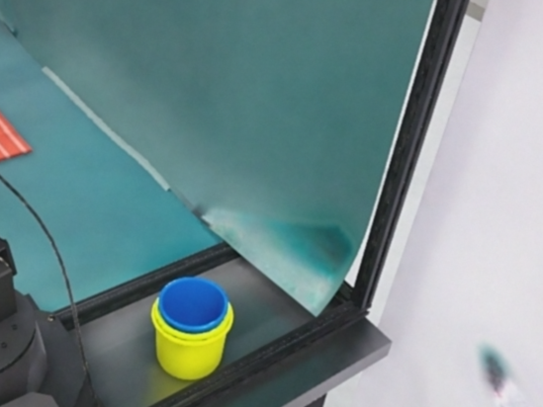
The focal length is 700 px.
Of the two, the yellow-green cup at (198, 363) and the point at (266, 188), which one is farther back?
point at (266, 188)
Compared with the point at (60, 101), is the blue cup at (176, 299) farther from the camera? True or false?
False.
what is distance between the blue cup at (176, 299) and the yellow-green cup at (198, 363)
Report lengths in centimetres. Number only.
7.3
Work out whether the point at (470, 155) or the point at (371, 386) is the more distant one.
point at (371, 386)
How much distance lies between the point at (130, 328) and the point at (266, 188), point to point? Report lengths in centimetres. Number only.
23.9
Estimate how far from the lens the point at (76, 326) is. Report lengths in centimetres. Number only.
60.3
